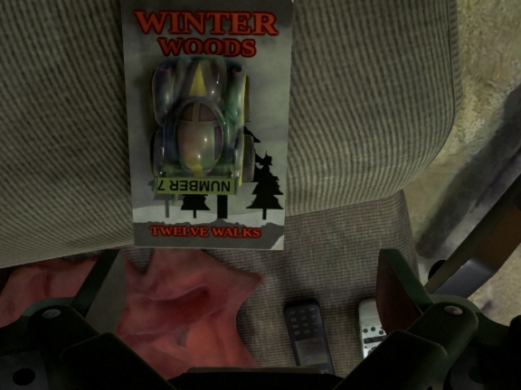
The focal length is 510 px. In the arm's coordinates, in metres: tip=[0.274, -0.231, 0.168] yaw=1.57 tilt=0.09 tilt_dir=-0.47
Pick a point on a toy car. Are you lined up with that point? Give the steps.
Toy car: pixel (212, 150)
Going straight down, the gripper lands at: (257, 136)
Offset right in the image ~ -0.025 m
Offset up in the image ~ 0.005 m, ignoring height (the point only appears below the landing spot because of the viewpoint)
Image right, in the arm's axes = (cos(yaw), sin(yaw)) = (cos(1.57), sin(1.57)) = (0.001, 1.000)
Image up, in the arm's axes = (-sin(yaw), cos(yaw)) = (-1.000, 0.001)
Move = offset right * image right + offset up * image up = -0.025 * (0.001, 1.000) + 0.005 * (-1.000, 0.001) = (-0.005, -0.025) m
Target = tip + move = (0.274, -0.231) + (-0.005, -0.025) = (0.269, -0.256) m
Distance to move = sqrt((-0.005)**2 + (-0.025)**2) = 0.025 m
Lined up (within 0.02 m)? 0.025 >= 0.02, so no
